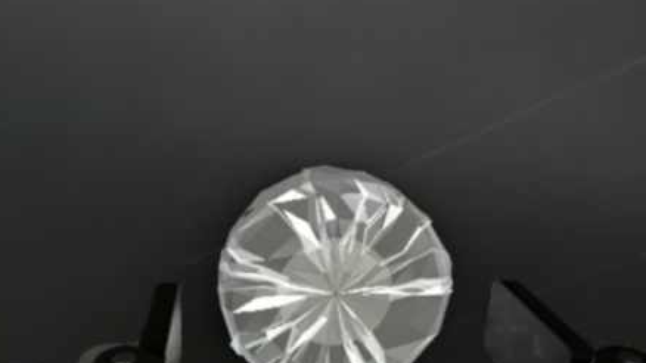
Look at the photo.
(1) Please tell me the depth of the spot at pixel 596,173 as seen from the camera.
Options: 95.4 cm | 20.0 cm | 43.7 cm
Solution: 20.0 cm
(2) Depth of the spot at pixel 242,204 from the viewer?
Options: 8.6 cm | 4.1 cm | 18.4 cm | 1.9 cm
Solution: 18.4 cm
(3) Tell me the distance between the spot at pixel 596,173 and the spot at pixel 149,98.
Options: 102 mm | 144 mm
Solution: 144 mm
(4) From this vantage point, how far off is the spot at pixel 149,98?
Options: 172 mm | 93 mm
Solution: 172 mm
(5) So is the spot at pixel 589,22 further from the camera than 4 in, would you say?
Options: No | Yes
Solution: Yes
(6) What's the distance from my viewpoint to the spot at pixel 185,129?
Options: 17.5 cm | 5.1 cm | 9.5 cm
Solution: 17.5 cm
